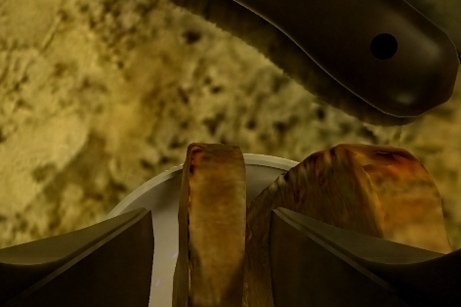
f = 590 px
* **sideways move to the dark brown spoon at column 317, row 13:** 3.6 centimeters to the right
* **the dark brown spoon depth (from camera):** 19.5 centimeters
* **the point at column 346, row 116 horizontal offset from tool tip:** 4.8 centimeters to the right
